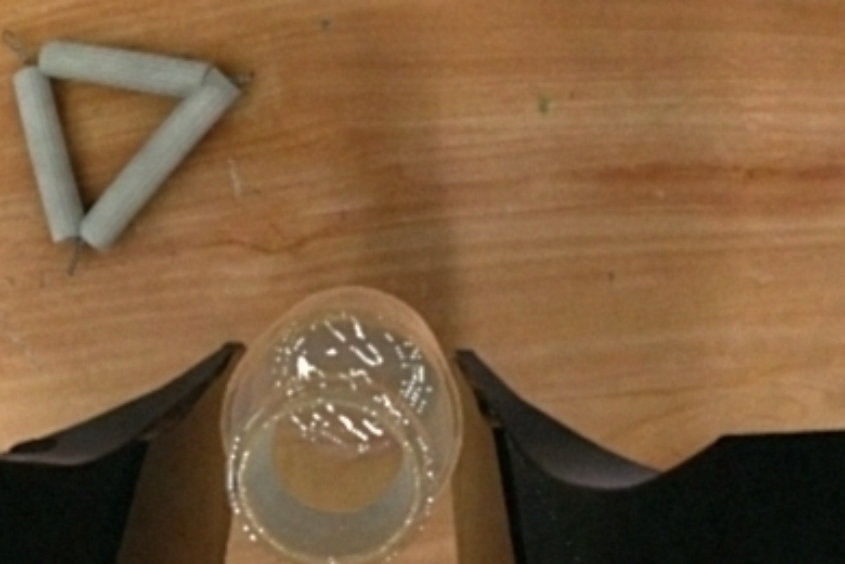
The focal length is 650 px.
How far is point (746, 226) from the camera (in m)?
0.18
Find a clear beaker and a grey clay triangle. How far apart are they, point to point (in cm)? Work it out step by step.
Clear beaker: at (300, 452), depth ≈ 15.9 cm
Grey clay triangle: at (128, 70), depth ≈ 16.8 cm
Difference across the image ≈ 11.6 cm
Depth difference = 16.8 - 15.9 = 0.9 cm
Distance = √(difference across the image² + depth difference²) = √(11.6² + 0.9²) = 11.6 cm
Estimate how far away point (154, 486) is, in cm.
8.5
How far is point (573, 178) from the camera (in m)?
0.18
